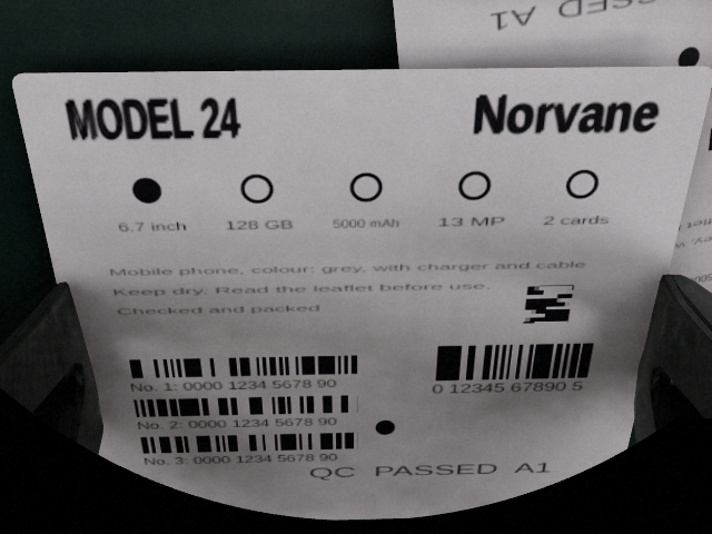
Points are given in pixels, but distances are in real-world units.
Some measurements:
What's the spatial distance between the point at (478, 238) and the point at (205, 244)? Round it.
Roughly 3 centimeters.
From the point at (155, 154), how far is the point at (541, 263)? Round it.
Best guess: 5 centimeters.
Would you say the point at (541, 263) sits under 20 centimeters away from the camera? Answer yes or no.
yes
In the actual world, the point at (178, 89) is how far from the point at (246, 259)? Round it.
Just about 2 centimeters.
